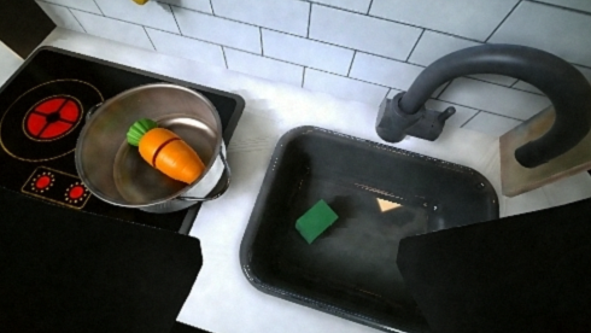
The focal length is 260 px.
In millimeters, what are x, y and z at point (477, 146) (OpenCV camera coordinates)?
(210, -23, 303)

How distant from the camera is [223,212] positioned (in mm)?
261

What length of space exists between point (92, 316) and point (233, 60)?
1.029 ft

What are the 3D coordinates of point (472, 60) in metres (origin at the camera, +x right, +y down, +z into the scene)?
(0.126, -0.075, 0.186)

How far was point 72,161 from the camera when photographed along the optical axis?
0.891ft

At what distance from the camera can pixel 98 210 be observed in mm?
253

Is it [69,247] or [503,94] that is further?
[503,94]

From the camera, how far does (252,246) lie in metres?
0.25

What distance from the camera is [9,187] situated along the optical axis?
10.15 inches

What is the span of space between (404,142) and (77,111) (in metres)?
0.37

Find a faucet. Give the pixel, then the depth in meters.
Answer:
(395,118), 0.265 meters

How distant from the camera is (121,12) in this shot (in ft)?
0.97

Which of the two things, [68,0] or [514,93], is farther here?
[68,0]

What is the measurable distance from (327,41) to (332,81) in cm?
5.4

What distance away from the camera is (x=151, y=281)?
6.6 centimetres

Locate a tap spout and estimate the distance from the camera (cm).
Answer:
(534,66), 16.7 cm

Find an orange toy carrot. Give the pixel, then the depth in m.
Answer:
[154,146], 0.238 m

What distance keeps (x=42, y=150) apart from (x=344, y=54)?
330mm

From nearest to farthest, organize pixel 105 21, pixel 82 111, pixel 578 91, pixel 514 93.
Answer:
pixel 578 91
pixel 514 93
pixel 82 111
pixel 105 21

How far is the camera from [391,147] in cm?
29.1

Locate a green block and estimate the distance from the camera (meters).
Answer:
(314,223), 0.282 meters

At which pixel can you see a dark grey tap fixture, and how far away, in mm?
[436, 130], 267 mm
